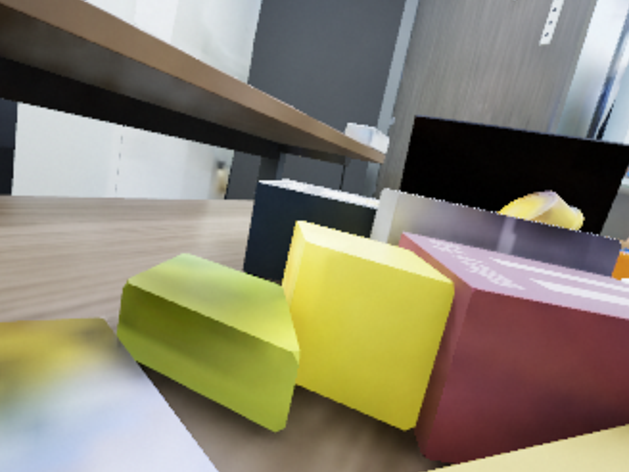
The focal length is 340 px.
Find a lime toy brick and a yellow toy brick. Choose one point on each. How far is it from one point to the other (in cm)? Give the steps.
Lime toy brick: at (202, 315), depth ≈ 7.8 cm
Yellow toy brick: at (396, 300), depth ≈ 8.1 cm
Difference across the image ≈ 4.5 cm
Depth difference = 8.1 − 7.8 = 0.3 cm
Total distance = √(difference across the image² + depth difference²) = √(4.5² + 0.3²) = 4.5 cm
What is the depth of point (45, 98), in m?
0.473
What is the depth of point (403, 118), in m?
2.029
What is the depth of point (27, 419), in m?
0.059
